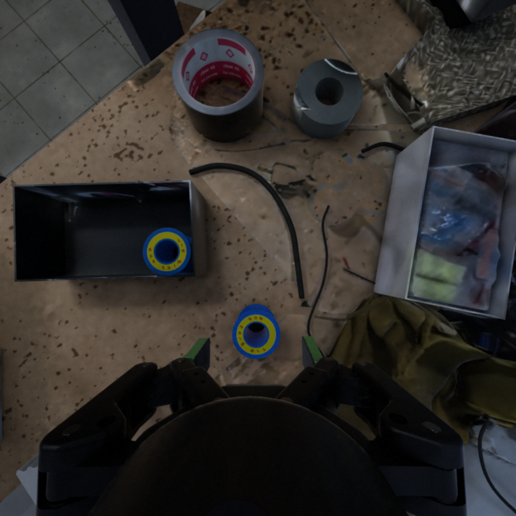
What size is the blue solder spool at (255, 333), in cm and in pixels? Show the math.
Actual size ~ 6.5 cm
Edge pixels: (243, 308), (267, 356)
Size in pixels = sqrt((267 - 243)**2 + (356 - 308)**2) = 54 px
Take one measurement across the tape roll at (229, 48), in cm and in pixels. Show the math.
Actual size ~ 9.6 cm
Edge pixels: (174, 85), (263, 85)
Size in pixels = 263 - 174 = 89 px
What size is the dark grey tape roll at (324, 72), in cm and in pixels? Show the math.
Actual size ~ 7.8 cm
Edge pixels: (294, 92), (359, 106)
Size in pixels = sqrt((359 - 294)**2 + (106 - 92)**2) = 66 px
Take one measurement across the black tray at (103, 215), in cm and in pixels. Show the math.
Actual size ~ 10.0 cm
Edge pixels: (108, 182), (111, 279)
Size in pixels = sqrt((111 - 108)**2 + (279 - 182)**2) = 97 px
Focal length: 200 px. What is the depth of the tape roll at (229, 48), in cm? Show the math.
Depth = focal length * actual size / size in pixels = 200 * 9.6 / 89 = 21.6 cm
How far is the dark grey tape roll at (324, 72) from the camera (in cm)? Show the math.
Depth = focal length * actual size / size in pixels = 200 * 7.8 / 66 = 23.6 cm
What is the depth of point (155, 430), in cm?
7.3
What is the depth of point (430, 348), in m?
0.201
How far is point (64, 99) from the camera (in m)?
1.070
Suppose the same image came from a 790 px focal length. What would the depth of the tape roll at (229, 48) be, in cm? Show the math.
Depth = focal length * actual size / size in pixels = 790 * 9.6 / 89 = 85.2 cm
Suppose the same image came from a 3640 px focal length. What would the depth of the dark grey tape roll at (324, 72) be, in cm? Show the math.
Depth = focal length * actual size / size in pixels = 3640 * 7.8 / 66 = 430.2 cm
